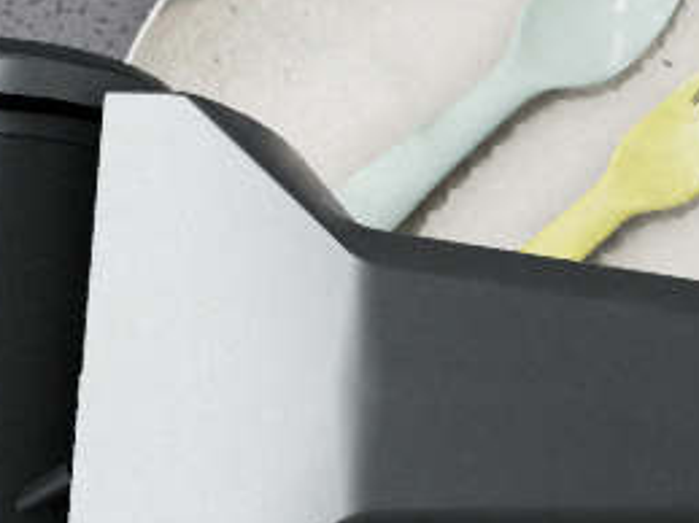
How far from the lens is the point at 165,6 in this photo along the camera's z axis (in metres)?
0.591

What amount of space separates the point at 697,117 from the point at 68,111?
30.6 centimetres

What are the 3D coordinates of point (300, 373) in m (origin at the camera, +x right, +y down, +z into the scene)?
(-0.006, 0.014, 0.294)

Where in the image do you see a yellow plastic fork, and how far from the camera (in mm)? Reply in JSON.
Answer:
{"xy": [646, 155], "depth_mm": 595}

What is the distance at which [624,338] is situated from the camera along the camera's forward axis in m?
0.299

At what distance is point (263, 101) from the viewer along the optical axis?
608 millimetres

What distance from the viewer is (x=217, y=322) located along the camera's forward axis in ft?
0.972

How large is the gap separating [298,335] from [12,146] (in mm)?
48

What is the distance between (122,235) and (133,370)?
1.8 centimetres

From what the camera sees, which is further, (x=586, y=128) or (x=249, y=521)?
(x=586, y=128)

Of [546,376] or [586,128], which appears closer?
[546,376]

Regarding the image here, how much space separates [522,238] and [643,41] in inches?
2.43

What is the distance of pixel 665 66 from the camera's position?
1.985 ft

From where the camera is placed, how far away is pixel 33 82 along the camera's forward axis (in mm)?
307

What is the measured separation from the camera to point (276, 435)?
0.292 metres

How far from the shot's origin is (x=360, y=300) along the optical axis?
29.6 cm

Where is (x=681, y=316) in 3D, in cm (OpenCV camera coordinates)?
(4.4, 0.7, 30.1)
